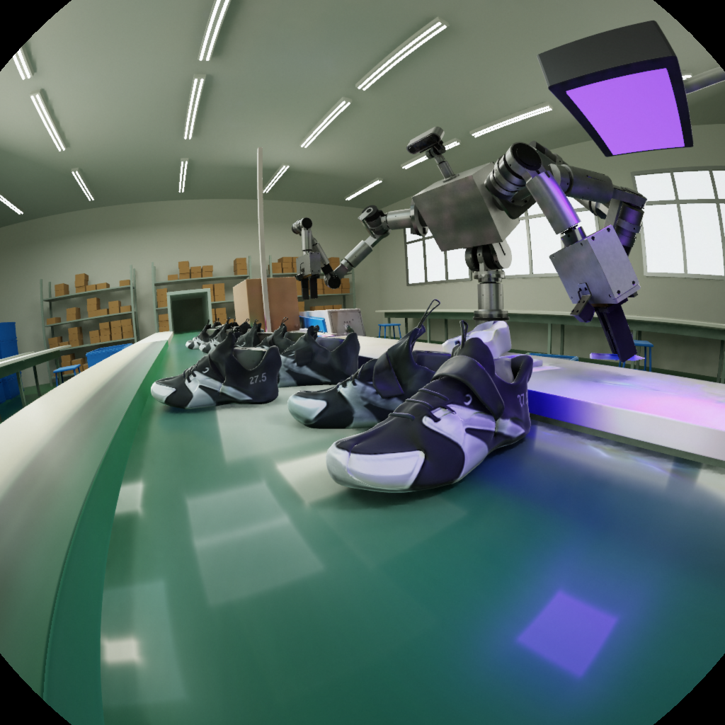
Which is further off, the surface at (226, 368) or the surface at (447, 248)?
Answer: From the camera's viewpoint, the farther of the surface at (226, 368) and the surface at (447, 248) is the surface at (447, 248).
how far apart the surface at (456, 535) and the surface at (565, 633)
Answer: The straight-line distance between the surface at (456, 535) and the surface at (565, 633) is 0.099 m.
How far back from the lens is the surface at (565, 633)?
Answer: The surface at (565, 633) appears at a camera distance of 0.090 m.
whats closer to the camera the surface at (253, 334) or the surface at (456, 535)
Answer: From the camera's viewpoint, the closer of the surface at (253, 334) and the surface at (456, 535) is the surface at (456, 535).
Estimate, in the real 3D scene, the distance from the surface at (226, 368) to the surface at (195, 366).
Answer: distance from the surface at (226, 368) to the surface at (195, 366) is roughly 0.063 m
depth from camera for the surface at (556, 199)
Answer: Judging by eye, the surface at (556, 199) is 0.320 m from the camera.
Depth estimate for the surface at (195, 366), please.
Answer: Relative to the camera, the surface at (195, 366) sits at a depth of 0.491 m.
